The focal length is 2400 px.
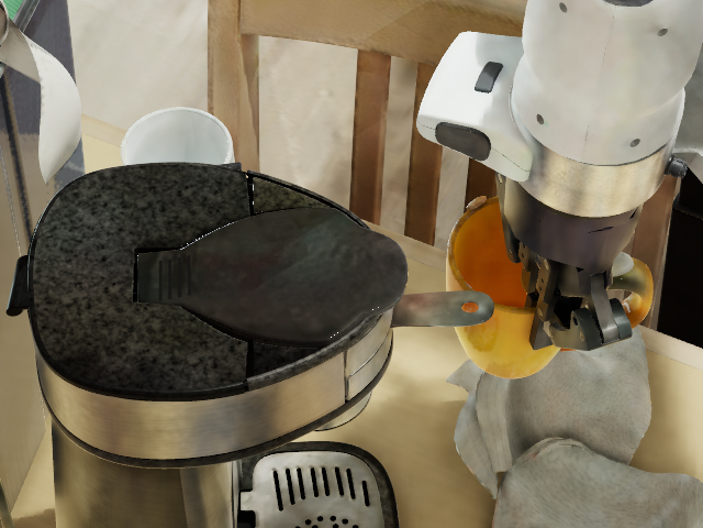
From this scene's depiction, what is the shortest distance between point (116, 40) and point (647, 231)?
1255 millimetres

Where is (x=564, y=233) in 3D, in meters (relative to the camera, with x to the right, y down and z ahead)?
(0.112, -0.016, 1.267)

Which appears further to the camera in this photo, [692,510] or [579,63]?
[692,510]

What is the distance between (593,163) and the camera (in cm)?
120.0

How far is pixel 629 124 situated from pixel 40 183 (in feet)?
1.380

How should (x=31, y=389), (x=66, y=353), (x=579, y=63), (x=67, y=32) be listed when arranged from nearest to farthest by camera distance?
(x=579, y=63) → (x=66, y=353) → (x=67, y=32) → (x=31, y=389)

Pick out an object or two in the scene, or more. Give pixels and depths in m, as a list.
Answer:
- drip tray (303,509): 1.536 m
- coffee machine component (417,311): 1.308 m

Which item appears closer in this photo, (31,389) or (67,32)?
(67,32)

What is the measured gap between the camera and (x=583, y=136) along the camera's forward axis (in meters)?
1.190

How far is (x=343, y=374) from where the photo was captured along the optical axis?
4.191 feet

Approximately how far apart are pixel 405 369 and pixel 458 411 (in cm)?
5.0

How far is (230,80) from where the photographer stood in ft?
5.850

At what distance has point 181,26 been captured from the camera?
113.63 inches

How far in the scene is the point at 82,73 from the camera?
2845 millimetres

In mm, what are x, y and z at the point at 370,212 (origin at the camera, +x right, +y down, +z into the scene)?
(15, -40, 1859)

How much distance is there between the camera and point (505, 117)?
122.8 cm

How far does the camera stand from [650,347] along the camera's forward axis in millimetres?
1635

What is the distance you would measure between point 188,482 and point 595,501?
0.332 meters
